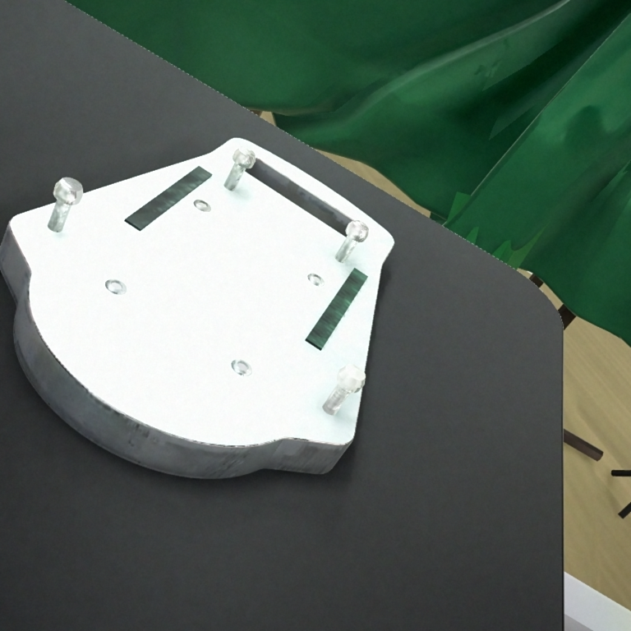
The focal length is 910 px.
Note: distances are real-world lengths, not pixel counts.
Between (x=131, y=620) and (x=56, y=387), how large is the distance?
0.335 ft

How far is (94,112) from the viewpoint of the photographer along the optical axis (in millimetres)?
576

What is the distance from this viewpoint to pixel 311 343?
18.09 inches

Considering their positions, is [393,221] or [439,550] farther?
[393,221]

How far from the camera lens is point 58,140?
1.746 feet

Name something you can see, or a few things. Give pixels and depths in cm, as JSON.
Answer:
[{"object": "thick white plate", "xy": [254, 285], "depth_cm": 47.5}]

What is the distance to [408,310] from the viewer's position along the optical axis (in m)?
0.58

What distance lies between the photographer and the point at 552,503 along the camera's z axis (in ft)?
1.63

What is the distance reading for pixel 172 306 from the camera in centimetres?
43.0

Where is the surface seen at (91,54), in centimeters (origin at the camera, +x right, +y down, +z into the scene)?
(-15.6, -18.2, 63.3)

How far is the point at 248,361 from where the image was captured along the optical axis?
0.43 m

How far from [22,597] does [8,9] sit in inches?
17.84

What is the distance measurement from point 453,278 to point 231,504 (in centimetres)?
30.5

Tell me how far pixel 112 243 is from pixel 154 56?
0.28 m

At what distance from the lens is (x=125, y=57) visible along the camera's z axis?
25.74 inches

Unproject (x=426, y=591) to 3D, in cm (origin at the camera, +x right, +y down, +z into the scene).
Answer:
(4.9, 12.3, 40.2)

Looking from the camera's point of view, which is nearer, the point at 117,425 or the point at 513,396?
the point at 117,425

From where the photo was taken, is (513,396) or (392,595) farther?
(513,396)
